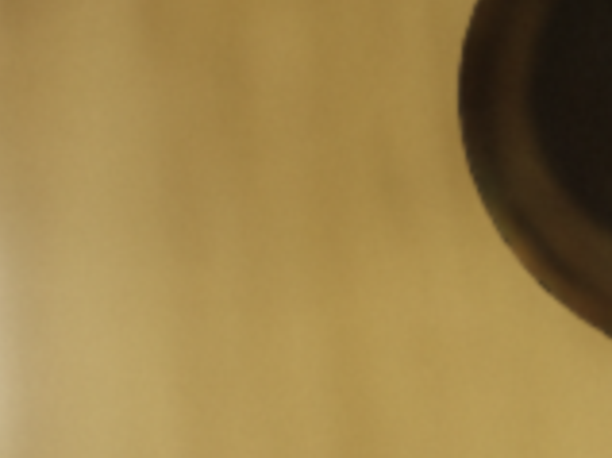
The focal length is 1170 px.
In this image, the depth of point column 602, row 101 is roughly 11.3 centimeters.
The distance from the camera to point column 610, row 159 is 11.2 centimeters.
In this image, the depth of point column 82, row 21 is roughly 11.4 centimeters.
The depth of point column 502, row 398 is 11.1 centimeters.
The distance between the camera and point column 71, row 279 comes out to 11.1 centimeters.
